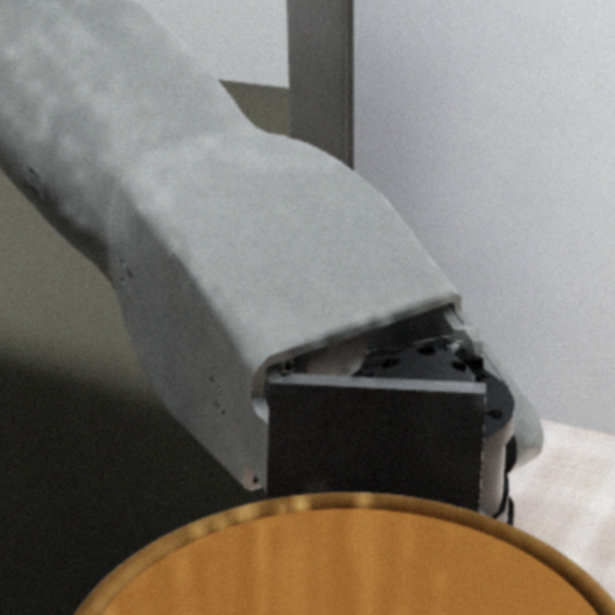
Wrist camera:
As far as I can tell, the surface at (134, 272) is 40.8 cm from the camera.
From where the picture was taken, the surface at (576, 132) is about 54.2 cm away.
When the surface at (24, 314) and the surface at (516, 116) are compared by camera distance, the farther is the surface at (24, 314).
The Euclidean distance from the surface at (308, 339) to the surface at (134, 272) measures 9.3 cm.
